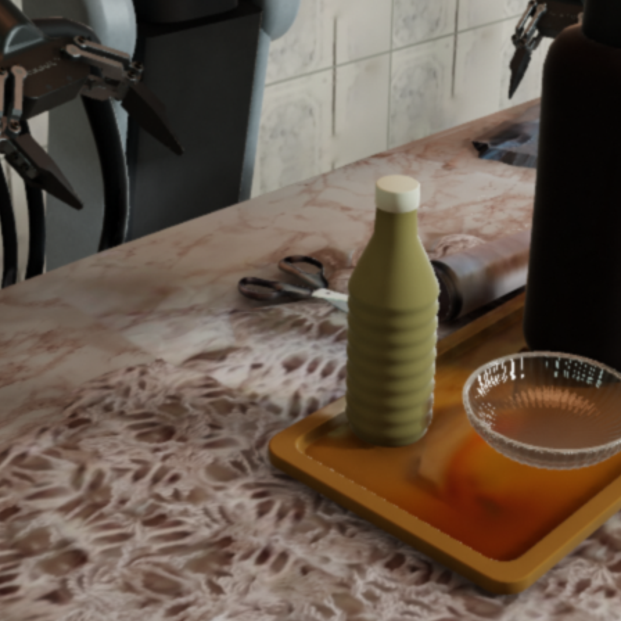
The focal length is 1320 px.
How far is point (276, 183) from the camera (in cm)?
220.9
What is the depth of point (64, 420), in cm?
90.3
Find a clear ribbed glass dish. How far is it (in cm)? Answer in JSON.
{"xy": [550, 434], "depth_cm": 90.2}
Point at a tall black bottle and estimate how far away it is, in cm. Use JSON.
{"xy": [596, 117], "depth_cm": 87.6}
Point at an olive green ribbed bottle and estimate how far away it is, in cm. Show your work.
Position in the image: (410, 320)
Edges: (348, 325), (436, 329)
Apparent size = √((436 - 348)² + (329 - 325)²) = 88 px
Real size ≈ 5.7 cm
Distance from the camera = focal length · real size / apparent size = 1320 · 5.7 / 88 = 85.5 cm
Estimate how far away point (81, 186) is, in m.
1.426
